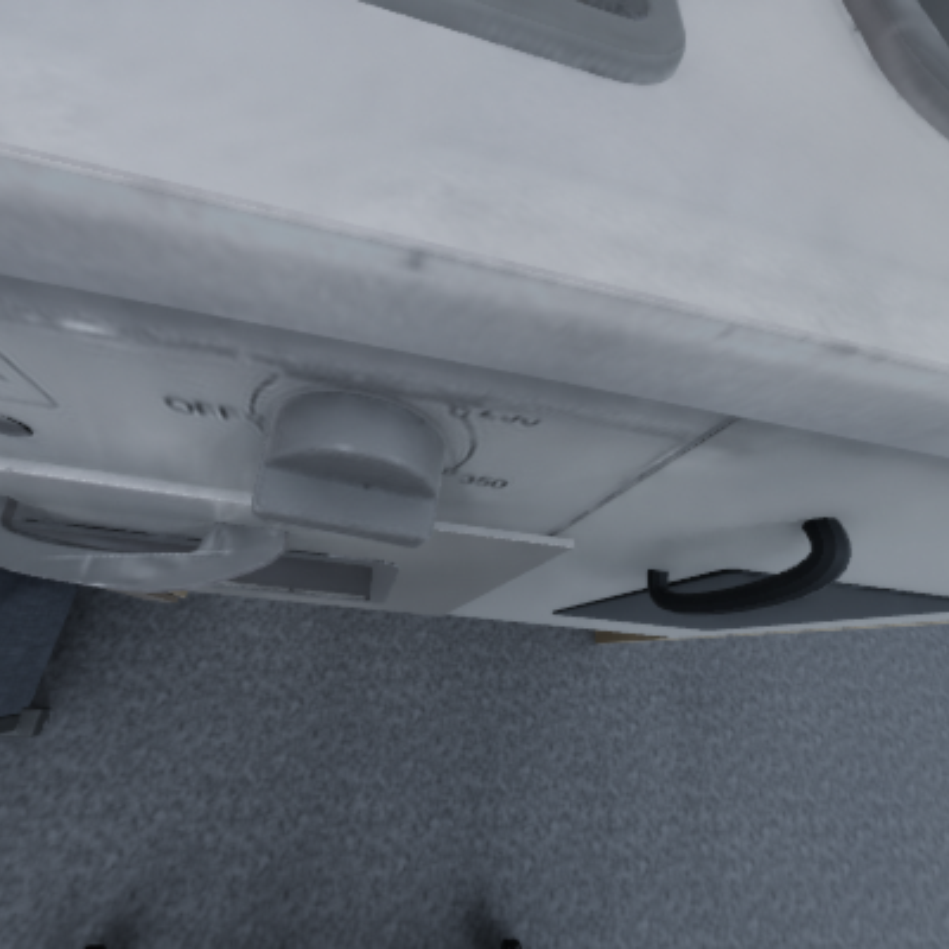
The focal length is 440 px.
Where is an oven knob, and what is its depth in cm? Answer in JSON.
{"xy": [321, 437], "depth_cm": 8.2}
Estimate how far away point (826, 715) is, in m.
0.714
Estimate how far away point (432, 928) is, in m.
0.516
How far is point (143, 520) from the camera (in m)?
0.179
